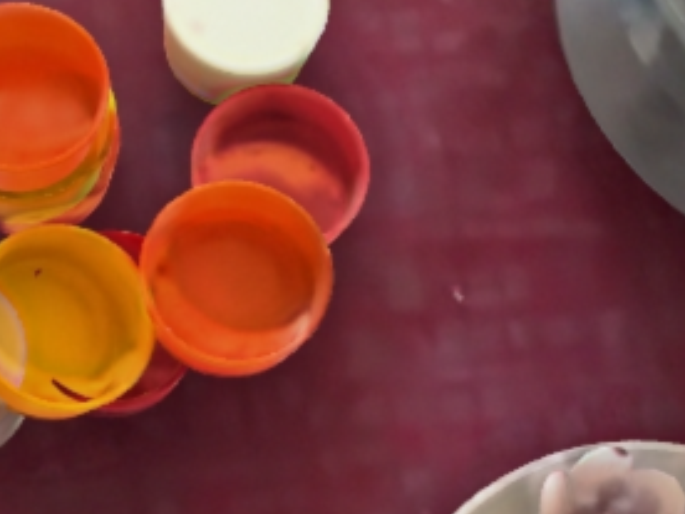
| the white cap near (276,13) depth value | 0.319 metres |
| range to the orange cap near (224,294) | 0.308 metres |
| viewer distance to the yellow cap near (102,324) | 0.306 metres |
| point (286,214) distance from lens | 0.304 metres |
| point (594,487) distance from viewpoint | 0.313 metres |
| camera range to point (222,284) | 0.308 metres |
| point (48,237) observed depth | 0.297 metres |
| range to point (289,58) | 0.317 metres |
